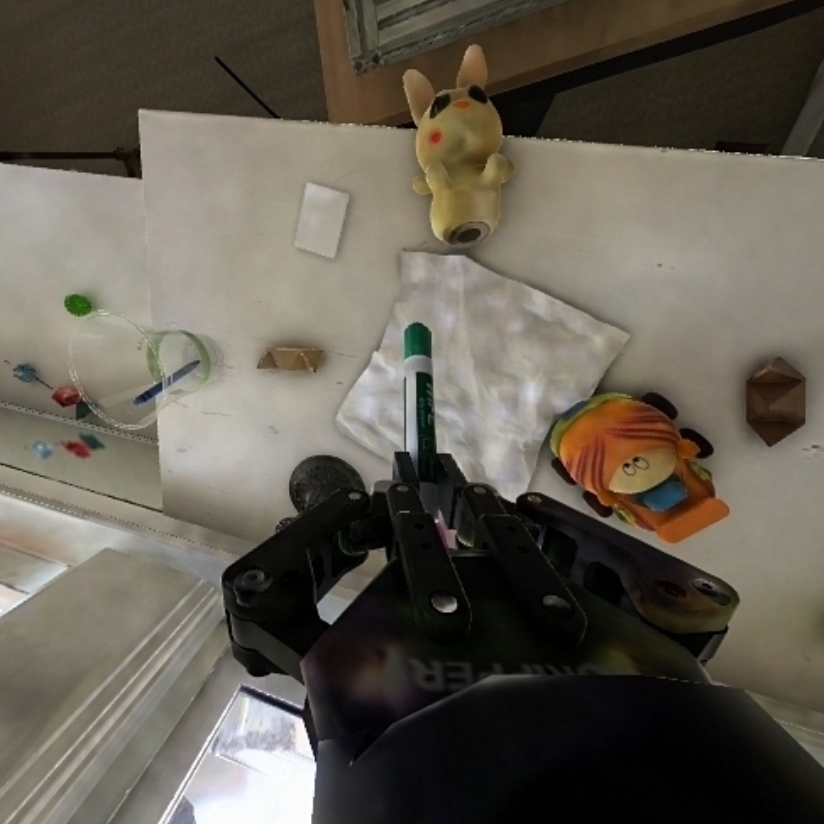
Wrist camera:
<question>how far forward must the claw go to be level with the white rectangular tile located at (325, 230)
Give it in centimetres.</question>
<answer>approx. 19 centimetres</answer>
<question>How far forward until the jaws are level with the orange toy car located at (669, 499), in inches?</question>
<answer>approx. 3 inches</answer>
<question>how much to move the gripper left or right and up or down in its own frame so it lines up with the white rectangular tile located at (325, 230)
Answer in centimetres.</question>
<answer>left 6 centimetres; up 14 centimetres</answer>
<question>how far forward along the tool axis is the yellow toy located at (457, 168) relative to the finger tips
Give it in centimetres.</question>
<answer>approx. 13 centimetres</answer>
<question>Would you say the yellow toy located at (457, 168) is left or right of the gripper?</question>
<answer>right</answer>
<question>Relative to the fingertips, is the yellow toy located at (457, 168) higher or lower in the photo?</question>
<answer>higher</answer>
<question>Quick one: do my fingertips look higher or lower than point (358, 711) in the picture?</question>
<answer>higher</answer>
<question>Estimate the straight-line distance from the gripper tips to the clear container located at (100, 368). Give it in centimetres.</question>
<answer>approx. 30 centimetres</answer>
